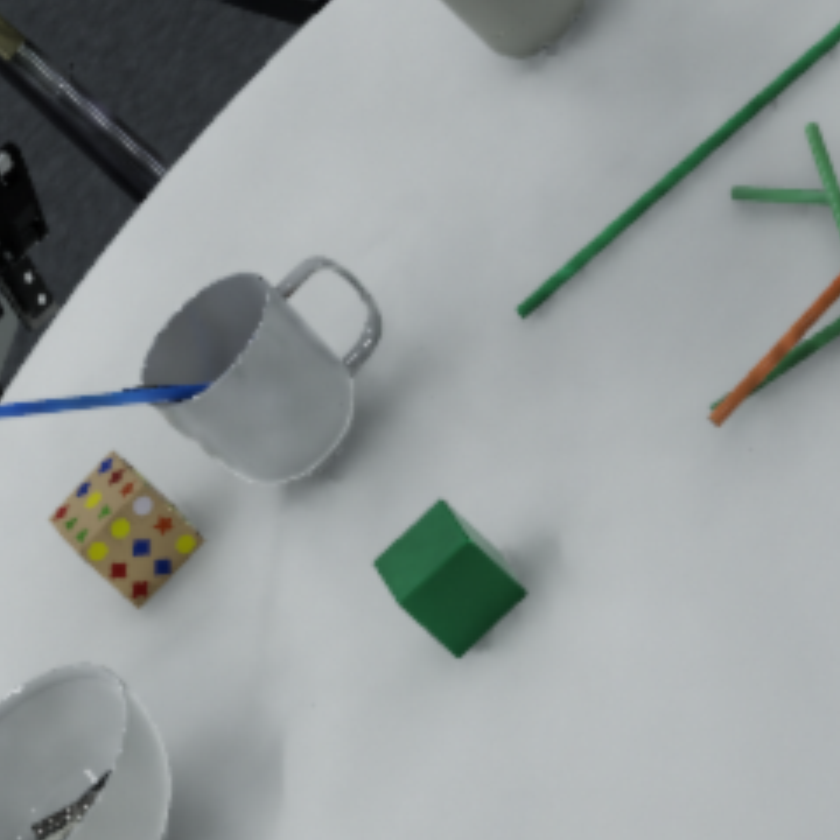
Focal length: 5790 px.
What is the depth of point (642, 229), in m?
3.09
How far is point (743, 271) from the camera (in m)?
3.00
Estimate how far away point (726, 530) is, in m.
2.87
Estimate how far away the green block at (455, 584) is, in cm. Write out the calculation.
True size ≈ 6.9 cm
Opposite edges: (403, 532), (496, 625)
Size in pixels = sqrt((496 - 403)^2 + (625 - 532)^2) = 132 px
Depth = focal length * true size / size in pixels = 5790 * 6.9 / 132 = 302.7 cm
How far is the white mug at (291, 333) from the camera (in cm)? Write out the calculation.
True size ≈ 12.5 cm
Opposite edges: (203, 450), (342, 266)
Size in pixels = sqrt((342 - 203)^2 + (450 - 266)^2) = 231 px
Depth = focal length * true size / size in pixels = 5790 * 12.5 / 231 = 313.3 cm
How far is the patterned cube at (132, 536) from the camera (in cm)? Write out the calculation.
True size ≈ 7.2 cm
Opposite edges: (80, 485), (171, 575)
Size in pixels = sqrt((171 - 80)^2 + (575 - 485)^2) = 128 px
Depth = focal length * true size / size in pixels = 5790 * 7.2 / 128 = 325.7 cm
